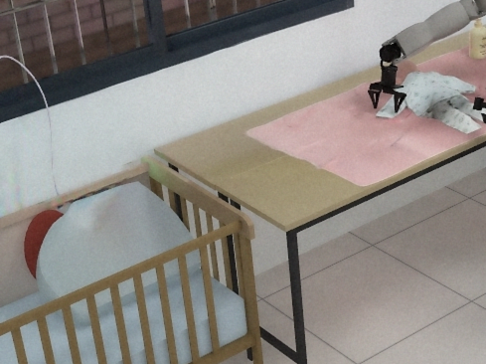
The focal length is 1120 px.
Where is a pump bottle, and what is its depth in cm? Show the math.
Location: (475, 41)
Opposite edges: (478, 29), (478, 58)
Apparent size = 58 - 29 = 29 px
Physical size ≈ 12.6 cm
Depth = focal length * physical size / apparent size = 1120 * 12.6 / 29 = 486.6 cm
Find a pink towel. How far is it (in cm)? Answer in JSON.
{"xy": [333, 127], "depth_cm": 421.5}
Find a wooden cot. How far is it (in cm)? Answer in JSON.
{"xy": [11, 286], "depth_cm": 390.4}
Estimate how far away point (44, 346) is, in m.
3.34
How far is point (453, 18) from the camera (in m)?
4.17
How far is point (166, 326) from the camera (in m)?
3.62
